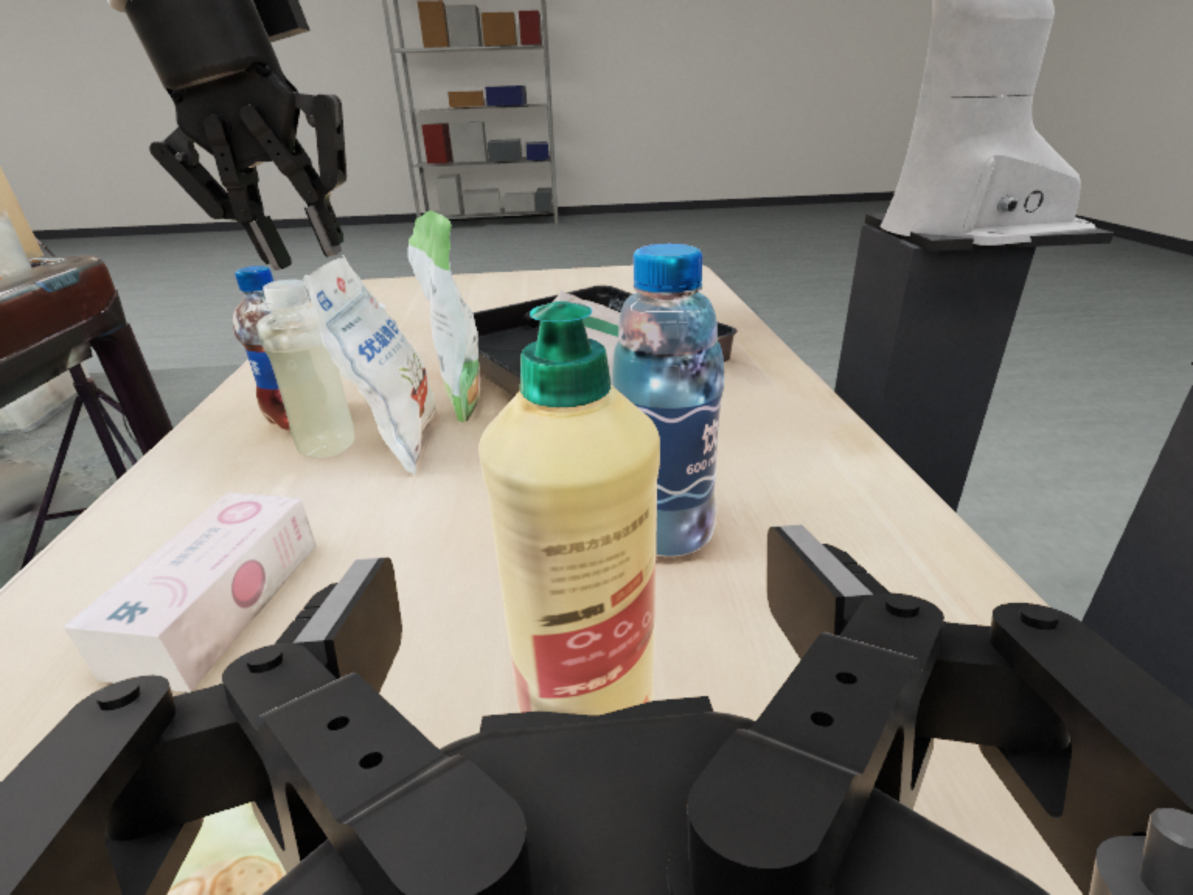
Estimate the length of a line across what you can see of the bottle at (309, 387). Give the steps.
Real size ≈ 13.5 cm
Opposite edges: (283, 309), (333, 455)
Size in the image = √((333 - 283)² + (455 - 309)²) = 154 px
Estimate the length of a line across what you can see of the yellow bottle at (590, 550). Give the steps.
Real size ≈ 5.5 cm
Opposite edges: (495, 550), (655, 550)
Size in the image = 655 - 495 = 160 px
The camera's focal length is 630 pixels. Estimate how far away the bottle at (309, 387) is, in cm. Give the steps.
Distance from the camera = focal length · real size / size in the image = 630 · 13.5 / 154 = 55.2 cm
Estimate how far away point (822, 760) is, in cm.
6.3
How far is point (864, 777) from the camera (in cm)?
6.4
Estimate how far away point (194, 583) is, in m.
0.37
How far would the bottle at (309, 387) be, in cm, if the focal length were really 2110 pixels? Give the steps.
Distance from the camera = focal length · real size / size in the image = 2110 · 13.5 / 154 = 185.0 cm
